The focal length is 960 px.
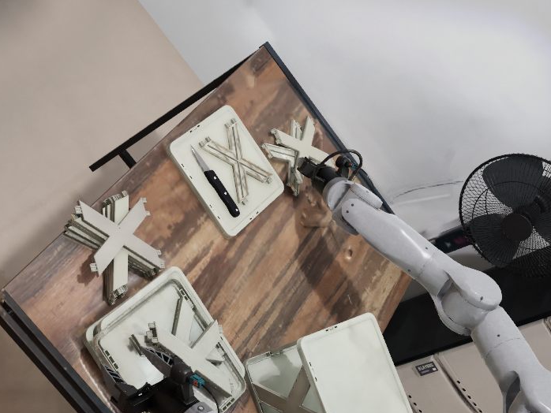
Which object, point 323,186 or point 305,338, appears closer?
point 305,338

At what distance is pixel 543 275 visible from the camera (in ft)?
9.036

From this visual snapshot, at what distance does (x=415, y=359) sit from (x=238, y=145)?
1.222 metres

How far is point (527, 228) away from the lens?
2.679 m

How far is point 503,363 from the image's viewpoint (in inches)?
72.81

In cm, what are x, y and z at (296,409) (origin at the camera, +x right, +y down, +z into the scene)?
(4.1, 39.9, 188.3)

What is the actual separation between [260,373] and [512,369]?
51.0 centimetres

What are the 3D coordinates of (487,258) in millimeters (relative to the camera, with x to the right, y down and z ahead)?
(634, 157, 2867)

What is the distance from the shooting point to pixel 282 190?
2.239m

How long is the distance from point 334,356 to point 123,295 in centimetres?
43.7

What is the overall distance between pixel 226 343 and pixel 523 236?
1.138 m

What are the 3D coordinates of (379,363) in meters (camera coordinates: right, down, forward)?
(0.217, 0.329, 2.001)

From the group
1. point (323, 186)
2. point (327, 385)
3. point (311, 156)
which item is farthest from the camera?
point (311, 156)

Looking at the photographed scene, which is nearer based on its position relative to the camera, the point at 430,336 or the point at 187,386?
the point at 187,386

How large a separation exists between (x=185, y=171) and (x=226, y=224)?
144mm

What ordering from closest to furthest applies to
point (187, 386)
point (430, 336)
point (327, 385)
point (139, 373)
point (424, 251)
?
point (187, 386) → point (139, 373) → point (327, 385) → point (424, 251) → point (430, 336)

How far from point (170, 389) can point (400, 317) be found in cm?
204.8

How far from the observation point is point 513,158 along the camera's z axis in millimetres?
2668

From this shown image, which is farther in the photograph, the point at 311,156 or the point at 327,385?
the point at 311,156

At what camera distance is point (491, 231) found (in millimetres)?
2834

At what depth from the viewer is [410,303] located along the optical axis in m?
3.473

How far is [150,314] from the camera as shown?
179.2 cm

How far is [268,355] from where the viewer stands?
2.022 metres
